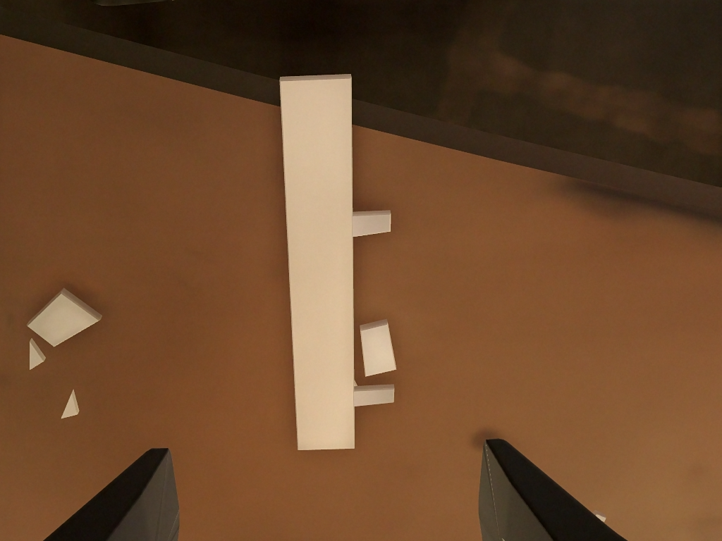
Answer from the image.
camera to the white chip located at (x=70, y=308) distance pls
A) 29 cm
B) 16 cm
B)
How far is the white strip located at (x=314, y=221) from me, looking through this camera?
A) 15 cm
B) 62 cm
C) 31 cm
D) 126 cm
A)
The point at (x=393, y=446) — depth?
A) 5 cm
B) 18 cm
C) 9 cm
B)
Find out if the point at (x=651, y=491) is farther than 15 cm from the camera
A) No
B) Yes
B)
Now find how far the white chip located at (x=70, y=308) is from the point at (x=328, y=513).
A) 8 cm
B) 5 cm
A)
